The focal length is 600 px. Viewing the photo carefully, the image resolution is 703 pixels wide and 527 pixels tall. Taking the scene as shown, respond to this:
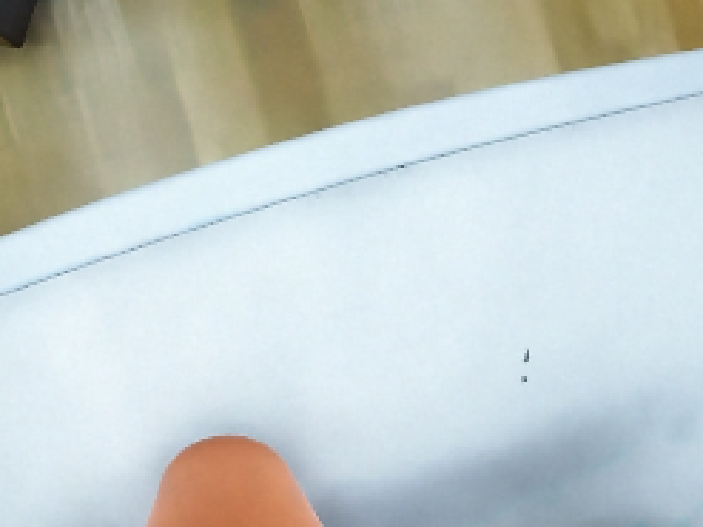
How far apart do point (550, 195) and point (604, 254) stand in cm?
2.1

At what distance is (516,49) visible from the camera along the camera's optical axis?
0.247 metres

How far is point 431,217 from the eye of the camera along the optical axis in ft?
0.417

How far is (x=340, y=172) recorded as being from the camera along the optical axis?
0.389 ft

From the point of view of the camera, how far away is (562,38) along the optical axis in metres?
0.252

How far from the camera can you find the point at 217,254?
0.386 ft

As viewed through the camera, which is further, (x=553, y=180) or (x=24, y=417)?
(x=553, y=180)

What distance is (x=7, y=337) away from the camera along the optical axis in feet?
0.357

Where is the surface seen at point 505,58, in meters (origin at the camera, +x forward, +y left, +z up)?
(0.246, -0.069, 0.087)

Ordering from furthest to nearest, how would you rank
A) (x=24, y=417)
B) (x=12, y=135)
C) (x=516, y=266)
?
(x=12, y=135) → (x=516, y=266) → (x=24, y=417)

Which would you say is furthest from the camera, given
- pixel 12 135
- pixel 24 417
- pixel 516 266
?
pixel 12 135

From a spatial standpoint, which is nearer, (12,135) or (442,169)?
(442,169)

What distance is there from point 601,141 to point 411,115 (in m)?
0.050

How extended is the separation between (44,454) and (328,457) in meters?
0.063

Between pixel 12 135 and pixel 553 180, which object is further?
pixel 12 135

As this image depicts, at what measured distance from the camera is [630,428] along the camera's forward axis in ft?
0.491

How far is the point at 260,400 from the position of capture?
4.85 inches

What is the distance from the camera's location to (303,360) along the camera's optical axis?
0.124 metres

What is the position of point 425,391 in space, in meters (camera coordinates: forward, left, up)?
(0.132, -0.017, -0.028)

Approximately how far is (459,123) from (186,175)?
57 mm

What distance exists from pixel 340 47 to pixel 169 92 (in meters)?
0.069

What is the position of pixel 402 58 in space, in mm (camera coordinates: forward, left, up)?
(236, -23, 82)

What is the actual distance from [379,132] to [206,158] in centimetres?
11.9
